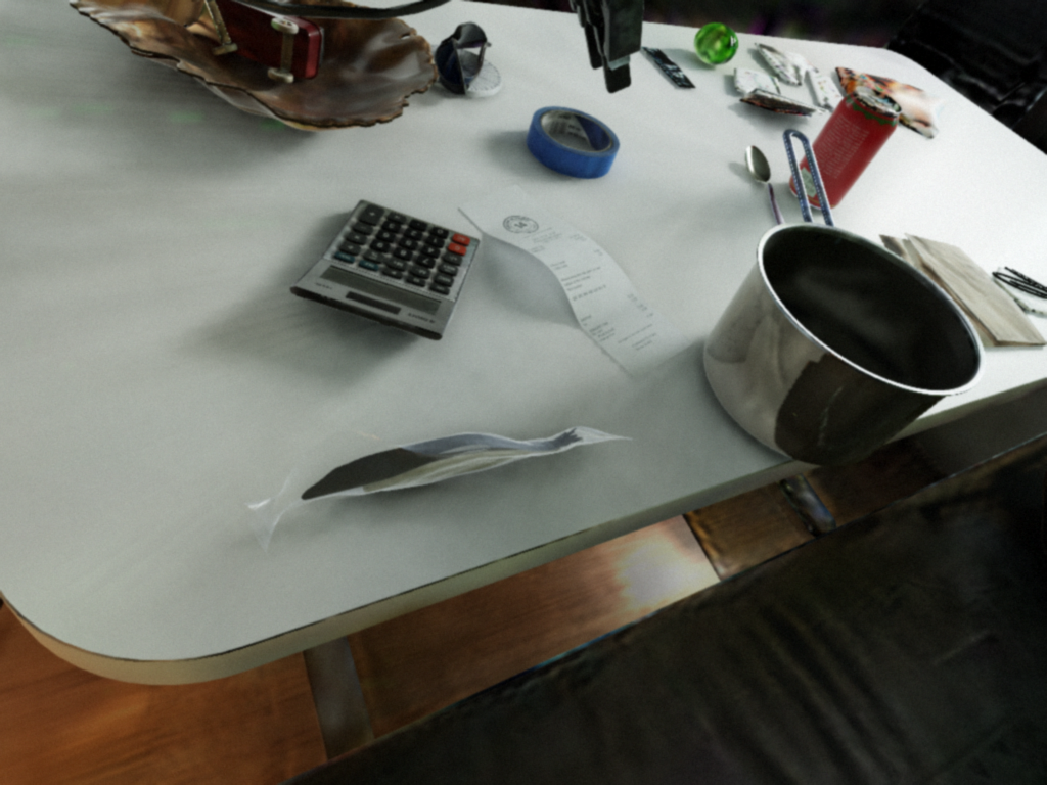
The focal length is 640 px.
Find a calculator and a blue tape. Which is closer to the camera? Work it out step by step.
Calculator: pixel (385, 284), depth ≈ 45.7 cm
Blue tape: pixel (602, 142), depth ≈ 69.1 cm
Comparison: 45.7 < 69.1
Closer: calculator
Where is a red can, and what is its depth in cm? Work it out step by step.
Position in the image: (855, 120)
Edges: (824, 125), (871, 161)
Size in pixels = √((871 − 824)² + (161 − 125)²) = 59 px
True size ≈ 6.6 cm
Distance from the camera = focal length × true size / size in pixels = 640 × 6.6 / 59 = 71.6 cm
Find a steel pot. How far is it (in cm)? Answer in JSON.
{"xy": [897, 348], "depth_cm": 52.1}
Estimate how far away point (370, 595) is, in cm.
33.3
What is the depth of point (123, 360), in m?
0.38
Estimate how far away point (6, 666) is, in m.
0.87
